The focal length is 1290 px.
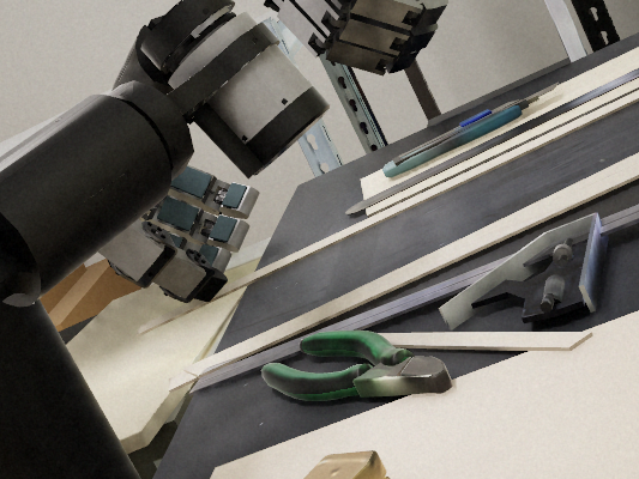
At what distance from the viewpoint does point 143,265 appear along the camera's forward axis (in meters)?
0.955

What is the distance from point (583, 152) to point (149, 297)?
1.080m

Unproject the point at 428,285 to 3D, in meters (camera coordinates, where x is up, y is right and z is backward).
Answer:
(-0.029, 0.069, -0.817)

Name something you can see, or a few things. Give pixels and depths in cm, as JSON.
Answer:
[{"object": "green handled pliers", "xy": [419, 375], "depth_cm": 64.5}, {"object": "combination square", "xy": [487, 282], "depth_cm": 73.2}, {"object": "long cream strip", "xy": [398, 277], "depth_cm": 84.5}, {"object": "grey metal rack", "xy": [339, 68], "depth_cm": 192.9}]

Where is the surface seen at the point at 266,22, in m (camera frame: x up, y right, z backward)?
(0.257, -0.062, -1.526)

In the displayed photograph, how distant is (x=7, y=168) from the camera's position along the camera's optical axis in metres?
0.665

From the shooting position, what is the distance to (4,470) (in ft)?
3.417

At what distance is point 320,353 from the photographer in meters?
0.772

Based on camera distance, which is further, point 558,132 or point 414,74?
point 414,74

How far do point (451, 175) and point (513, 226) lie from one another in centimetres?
22.0

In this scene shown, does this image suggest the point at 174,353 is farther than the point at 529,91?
Yes

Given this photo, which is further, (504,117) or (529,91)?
(529,91)

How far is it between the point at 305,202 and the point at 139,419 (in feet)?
1.131

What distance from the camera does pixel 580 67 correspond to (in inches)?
47.70

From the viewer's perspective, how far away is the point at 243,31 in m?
0.776

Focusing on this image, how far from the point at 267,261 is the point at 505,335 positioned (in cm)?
43.4

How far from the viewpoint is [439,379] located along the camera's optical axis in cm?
63.6

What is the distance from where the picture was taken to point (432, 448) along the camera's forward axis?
586 millimetres
